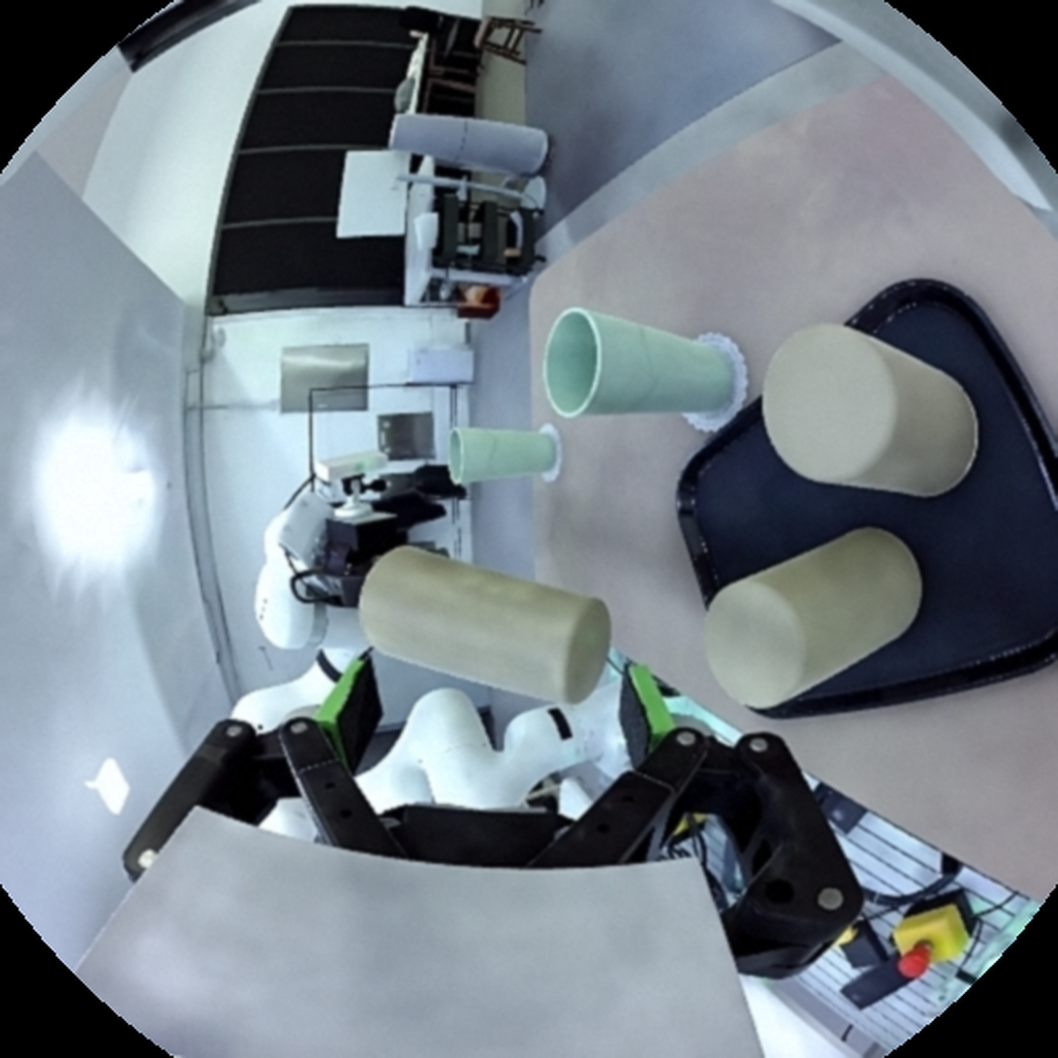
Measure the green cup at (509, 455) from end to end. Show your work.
Physical size ~ 17.4 cm
Opposite edges: (448, 455), (555, 455)
Size in the image = 555 - 448 = 107 px
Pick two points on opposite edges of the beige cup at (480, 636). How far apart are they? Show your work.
Physical size ~ 7.1 cm
Opposite edges: (469, 679), (498, 572)
Size in the image = sqrt((498 - 469)**2 + (679 - 572)**2) = 111 px
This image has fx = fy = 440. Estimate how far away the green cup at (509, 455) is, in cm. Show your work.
Distance from the camera = focal length * physical size / size in the image = 440 * 17.4 / 107 = 71.6 cm
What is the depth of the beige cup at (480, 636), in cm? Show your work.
Distance from the camera = focal length * physical size / size in the image = 440 * 7.1 / 111 = 28.1 cm
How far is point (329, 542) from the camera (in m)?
0.423
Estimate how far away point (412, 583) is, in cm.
28.2
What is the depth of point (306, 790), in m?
0.071
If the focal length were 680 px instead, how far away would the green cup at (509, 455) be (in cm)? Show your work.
Distance from the camera = focal length * physical size / size in the image = 680 * 17.4 / 107 = 110.6 cm
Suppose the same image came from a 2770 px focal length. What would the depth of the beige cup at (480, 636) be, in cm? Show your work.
Distance from the camera = focal length * physical size / size in the image = 2770 * 7.1 / 111 = 177.2 cm
